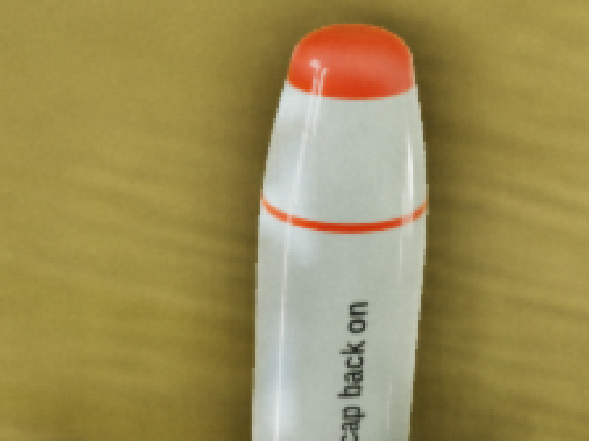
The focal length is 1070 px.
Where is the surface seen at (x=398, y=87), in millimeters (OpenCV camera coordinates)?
(11, -14, 114)

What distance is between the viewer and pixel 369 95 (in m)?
0.11

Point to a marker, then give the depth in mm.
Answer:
(314, 389), 131 mm

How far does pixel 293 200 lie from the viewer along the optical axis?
4.71 inches

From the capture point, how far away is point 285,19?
122 mm

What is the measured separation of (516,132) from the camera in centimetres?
13.0

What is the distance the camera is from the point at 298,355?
0.424ft

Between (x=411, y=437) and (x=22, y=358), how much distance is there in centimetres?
5.7

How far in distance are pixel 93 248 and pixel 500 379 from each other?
0.06m

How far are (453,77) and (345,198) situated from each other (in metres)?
0.02

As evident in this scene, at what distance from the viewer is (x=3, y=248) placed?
138mm

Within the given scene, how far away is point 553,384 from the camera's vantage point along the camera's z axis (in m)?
0.15

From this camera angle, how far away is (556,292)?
14.3 cm

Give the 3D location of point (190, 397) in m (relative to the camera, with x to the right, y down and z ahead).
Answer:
(-0.015, 0.025, 0.152)

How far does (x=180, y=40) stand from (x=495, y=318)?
0.188 feet
